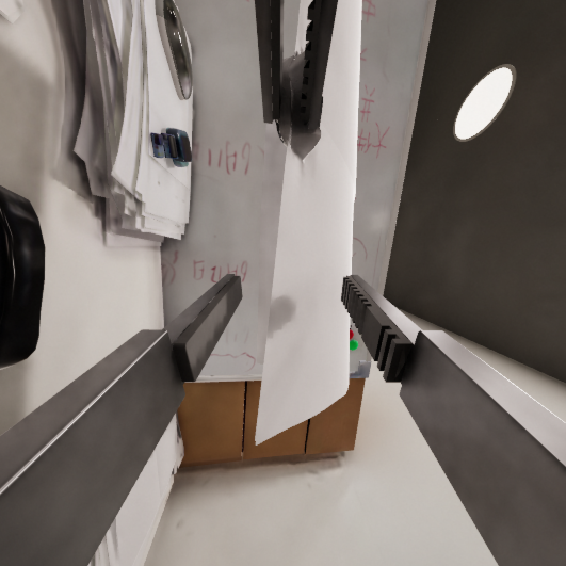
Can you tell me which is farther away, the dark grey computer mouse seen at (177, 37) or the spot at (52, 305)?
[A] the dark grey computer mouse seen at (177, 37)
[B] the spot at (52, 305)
A
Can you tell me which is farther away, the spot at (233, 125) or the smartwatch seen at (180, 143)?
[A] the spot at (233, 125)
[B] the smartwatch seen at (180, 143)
A
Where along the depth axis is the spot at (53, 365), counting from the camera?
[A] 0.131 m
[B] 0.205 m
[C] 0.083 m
B
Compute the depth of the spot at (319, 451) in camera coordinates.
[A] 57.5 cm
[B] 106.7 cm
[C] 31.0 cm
A
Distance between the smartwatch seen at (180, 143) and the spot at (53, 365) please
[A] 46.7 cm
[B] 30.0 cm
B
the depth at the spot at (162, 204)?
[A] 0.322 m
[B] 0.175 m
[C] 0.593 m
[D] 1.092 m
A
